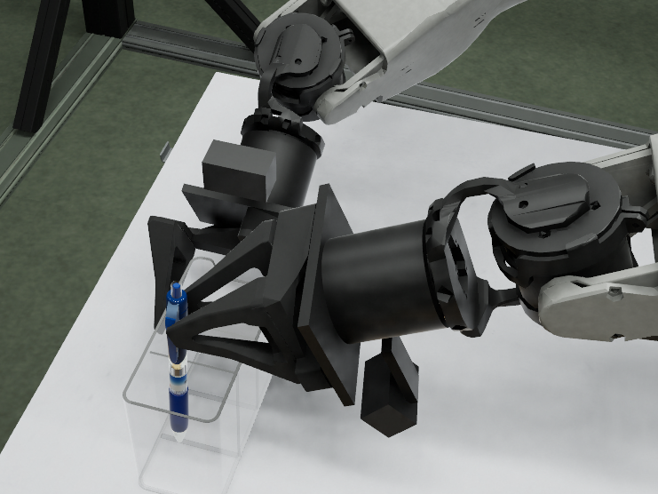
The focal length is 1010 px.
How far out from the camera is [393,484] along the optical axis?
0.69 m

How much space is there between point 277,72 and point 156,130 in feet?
4.22

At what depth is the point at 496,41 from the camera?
2.23 meters

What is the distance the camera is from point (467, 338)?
2.583 feet

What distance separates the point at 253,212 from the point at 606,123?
1462 millimetres

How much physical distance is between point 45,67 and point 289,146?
130.2cm

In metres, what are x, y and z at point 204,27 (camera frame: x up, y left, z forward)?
(0.480, 0.273, 2.220)

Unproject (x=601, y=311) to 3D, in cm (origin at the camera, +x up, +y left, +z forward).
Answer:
(-2.9, -12.4, 46.1)

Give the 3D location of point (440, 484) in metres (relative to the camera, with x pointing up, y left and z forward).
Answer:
(-0.163, -0.077, 0.695)

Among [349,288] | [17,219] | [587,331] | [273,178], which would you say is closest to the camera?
[587,331]

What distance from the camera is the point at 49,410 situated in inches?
28.49

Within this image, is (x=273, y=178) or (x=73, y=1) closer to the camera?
(x=273, y=178)

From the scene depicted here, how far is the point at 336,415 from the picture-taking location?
2.400 ft

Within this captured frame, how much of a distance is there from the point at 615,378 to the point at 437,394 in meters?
0.14

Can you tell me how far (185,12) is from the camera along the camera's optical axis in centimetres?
225.8

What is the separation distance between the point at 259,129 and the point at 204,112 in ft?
0.83

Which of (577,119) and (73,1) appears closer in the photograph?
(577,119)

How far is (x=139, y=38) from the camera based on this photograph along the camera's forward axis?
7.035ft

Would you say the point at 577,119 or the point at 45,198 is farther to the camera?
the point at 577,119

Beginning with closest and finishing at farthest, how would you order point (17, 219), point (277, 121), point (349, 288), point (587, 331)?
1. point (587, 331)
2. point (349, 288)
3. point (277, 121)
4. point (17, 219)

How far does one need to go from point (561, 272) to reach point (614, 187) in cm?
4.9

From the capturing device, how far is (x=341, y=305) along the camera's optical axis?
0.51 meters

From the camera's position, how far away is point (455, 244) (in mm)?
516
